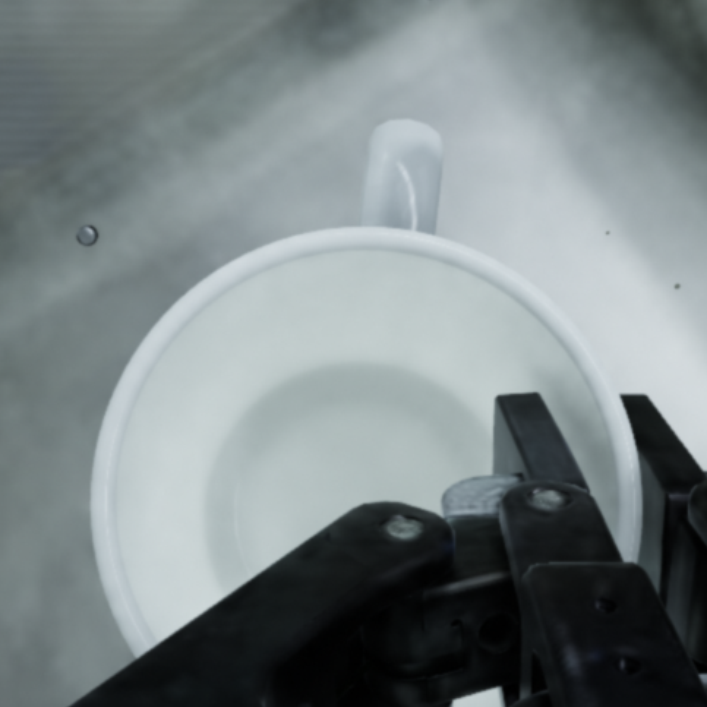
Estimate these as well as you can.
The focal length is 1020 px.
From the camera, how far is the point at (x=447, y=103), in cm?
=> I'd estimate 29.6 centimeters.
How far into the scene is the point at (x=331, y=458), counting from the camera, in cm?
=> Depth: 22.6 centimeters.
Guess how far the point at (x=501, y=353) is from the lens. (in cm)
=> Its depth is about 17.5 centimeters.
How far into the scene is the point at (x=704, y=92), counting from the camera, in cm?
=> Close to 29.5 centimeters.
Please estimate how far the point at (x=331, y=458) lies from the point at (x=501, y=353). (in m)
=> Roughly 0.064 meters.
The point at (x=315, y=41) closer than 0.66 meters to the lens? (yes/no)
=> Yes
